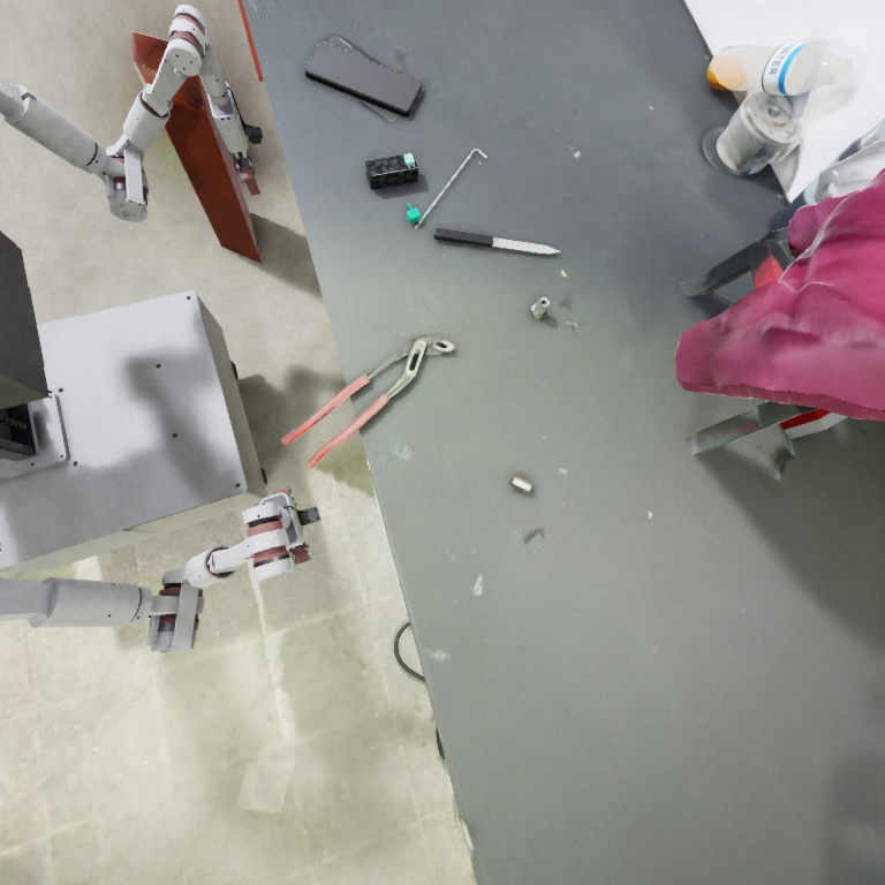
| farther target (the water bottle at (756, 61), the red handled pliers) | the water bottle |
| length (the dark grey phone) | 0.182 m |
